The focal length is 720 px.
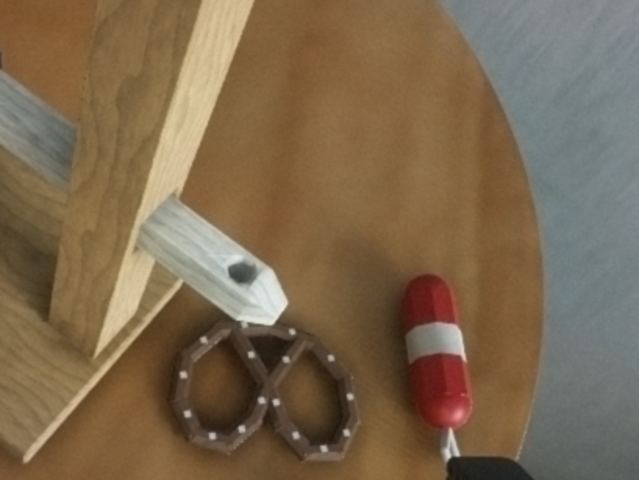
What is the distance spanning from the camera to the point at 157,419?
0.879 ft

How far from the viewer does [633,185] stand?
58.9 cm

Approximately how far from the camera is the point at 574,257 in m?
0.659

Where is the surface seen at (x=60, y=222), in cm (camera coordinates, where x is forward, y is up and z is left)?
(28.2, 0.7, 10.5)

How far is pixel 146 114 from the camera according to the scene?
155mm

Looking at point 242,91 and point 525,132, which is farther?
point 525,132

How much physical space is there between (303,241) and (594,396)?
0.543 meters

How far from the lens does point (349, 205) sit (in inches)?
14.27

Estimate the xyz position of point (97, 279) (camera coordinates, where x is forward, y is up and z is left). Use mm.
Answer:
(215, -12, 68)

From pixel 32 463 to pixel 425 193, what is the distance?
0.774 ft

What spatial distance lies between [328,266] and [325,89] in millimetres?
112

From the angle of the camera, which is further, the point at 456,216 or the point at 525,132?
the point at 525,132

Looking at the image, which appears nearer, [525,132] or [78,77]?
[78,77]

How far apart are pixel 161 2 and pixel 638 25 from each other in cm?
44.9

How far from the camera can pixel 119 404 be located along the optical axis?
265mm

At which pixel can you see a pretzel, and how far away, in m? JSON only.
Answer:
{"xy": [342, 377], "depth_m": 0.301}

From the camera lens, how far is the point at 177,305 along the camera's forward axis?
297 millimetres

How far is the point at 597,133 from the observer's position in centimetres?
57.0

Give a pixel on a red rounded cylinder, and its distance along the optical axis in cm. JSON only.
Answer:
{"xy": [421, 316], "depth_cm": 32.0}

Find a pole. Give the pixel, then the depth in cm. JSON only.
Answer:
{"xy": [255, 297], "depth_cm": 19.7}
